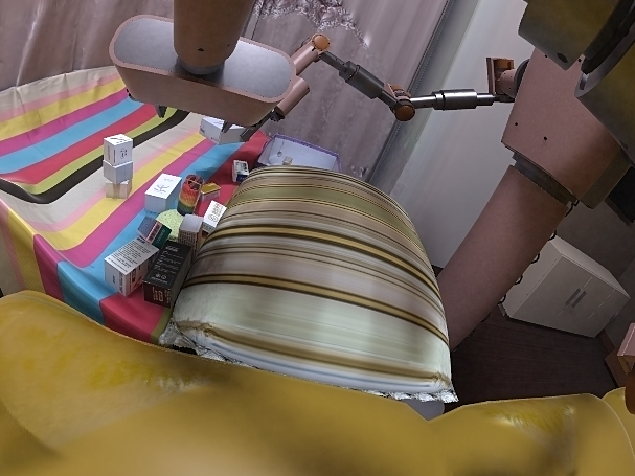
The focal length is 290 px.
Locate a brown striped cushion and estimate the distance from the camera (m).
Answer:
(281, 290), 0.341 m

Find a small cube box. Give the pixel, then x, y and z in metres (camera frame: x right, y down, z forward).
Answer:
[117,191], at (-0.356, -0.082, 0.431)

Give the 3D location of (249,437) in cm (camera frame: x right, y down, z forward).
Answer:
(-5.7, 16.5, 19.7)

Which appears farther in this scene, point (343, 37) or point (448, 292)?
point (343, 37)

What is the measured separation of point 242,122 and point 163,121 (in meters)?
0.72

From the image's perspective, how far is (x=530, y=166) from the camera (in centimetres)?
46.6

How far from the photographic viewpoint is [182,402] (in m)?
0.21

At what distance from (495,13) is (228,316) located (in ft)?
5.30

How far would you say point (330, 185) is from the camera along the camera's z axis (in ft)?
1.78

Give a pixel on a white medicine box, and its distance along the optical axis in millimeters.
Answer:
(118, 265), 284 millimeters

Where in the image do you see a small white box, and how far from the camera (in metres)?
(116, 150), 0.384 metres

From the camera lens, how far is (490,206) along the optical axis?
0.58 m

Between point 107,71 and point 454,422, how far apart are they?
122.1 cm

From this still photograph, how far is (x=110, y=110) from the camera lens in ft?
2.20

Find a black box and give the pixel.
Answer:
(172, 258)

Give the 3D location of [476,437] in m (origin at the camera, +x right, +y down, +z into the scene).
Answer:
(0.198, 0.250, 0.266)

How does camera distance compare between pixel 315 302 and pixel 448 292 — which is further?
pixel 448 292

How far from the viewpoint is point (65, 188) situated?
40.2 centimetres

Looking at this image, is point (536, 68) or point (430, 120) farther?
point (430, 120)

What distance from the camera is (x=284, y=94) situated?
7.94 inches

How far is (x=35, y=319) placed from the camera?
19.8cm

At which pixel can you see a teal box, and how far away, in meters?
(148, 229), 0.348 meters

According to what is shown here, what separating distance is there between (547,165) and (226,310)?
57.8 centimetres
